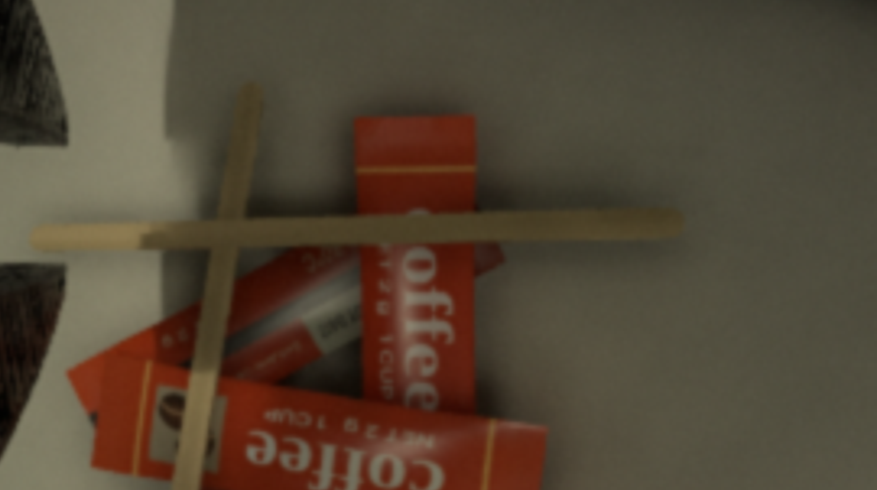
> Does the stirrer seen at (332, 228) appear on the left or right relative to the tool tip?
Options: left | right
right
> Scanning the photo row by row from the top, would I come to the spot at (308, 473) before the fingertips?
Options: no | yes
no
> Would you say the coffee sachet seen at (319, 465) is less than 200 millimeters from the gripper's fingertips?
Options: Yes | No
Yes
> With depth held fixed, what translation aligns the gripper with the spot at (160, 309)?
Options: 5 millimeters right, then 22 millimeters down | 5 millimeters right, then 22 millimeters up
5 millimeters right, then 22 millimeters down
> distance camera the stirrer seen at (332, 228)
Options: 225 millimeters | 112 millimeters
225 millimeters
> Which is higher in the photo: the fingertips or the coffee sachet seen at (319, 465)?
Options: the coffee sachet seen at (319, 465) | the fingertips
the fingertips
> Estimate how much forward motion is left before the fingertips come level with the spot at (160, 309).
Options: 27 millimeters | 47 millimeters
47 millimeters
